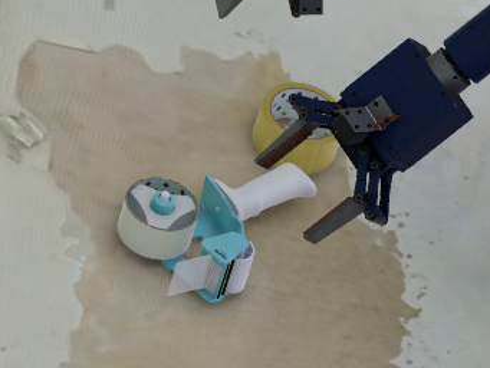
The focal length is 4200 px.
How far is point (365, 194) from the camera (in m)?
3.67
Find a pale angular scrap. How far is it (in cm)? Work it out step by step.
Pixel: (30, 134)
Edges: (0, 117), (38, 140)
Size in the image = √((38 − 0)² + (140 − 117)²) = 44 px
Physical size ≈ 5.0 cm
Depth = focal length × physical size / size in the image = 4200 × 5.0 / 44 = 477.3 cm
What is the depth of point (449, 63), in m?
3.65
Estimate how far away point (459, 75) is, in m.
3.69
